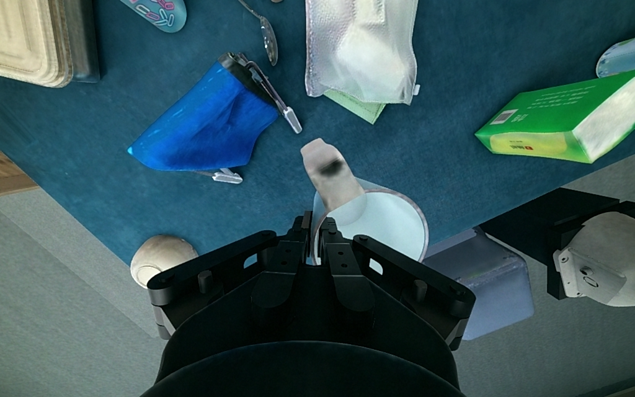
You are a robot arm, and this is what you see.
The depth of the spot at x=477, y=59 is 30.7 centimetres.
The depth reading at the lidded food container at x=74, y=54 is 24.7 centimetres.
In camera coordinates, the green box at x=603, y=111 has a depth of 21.8 centimetres.
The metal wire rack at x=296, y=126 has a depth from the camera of 30.3 centimetres.
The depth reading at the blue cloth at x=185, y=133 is 18.2 centimetres.
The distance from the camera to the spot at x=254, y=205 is 36.9 centimetres.
